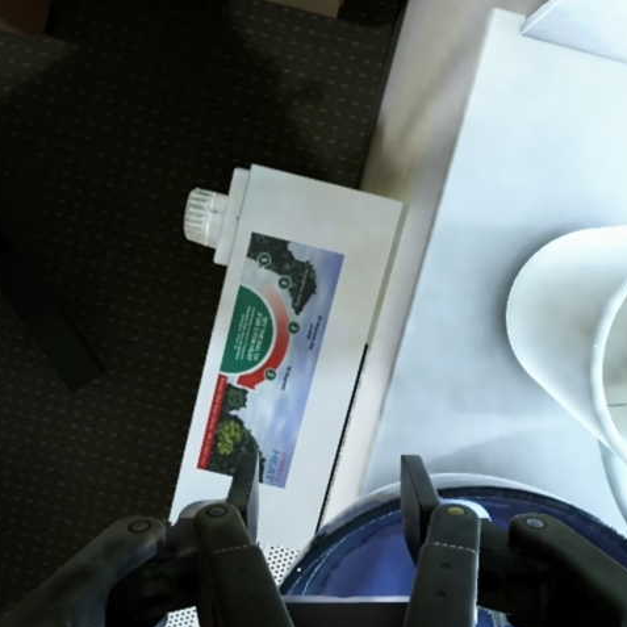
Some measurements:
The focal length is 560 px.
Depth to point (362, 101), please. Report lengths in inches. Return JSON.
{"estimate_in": 39}

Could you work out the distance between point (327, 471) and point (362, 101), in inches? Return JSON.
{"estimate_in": 29}

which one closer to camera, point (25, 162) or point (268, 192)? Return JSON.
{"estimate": "point (268, 192)"}

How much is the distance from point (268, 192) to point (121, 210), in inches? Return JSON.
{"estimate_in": 27}

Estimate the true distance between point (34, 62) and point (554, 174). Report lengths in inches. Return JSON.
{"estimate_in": 40}

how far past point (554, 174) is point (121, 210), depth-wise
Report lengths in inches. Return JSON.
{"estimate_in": 30}

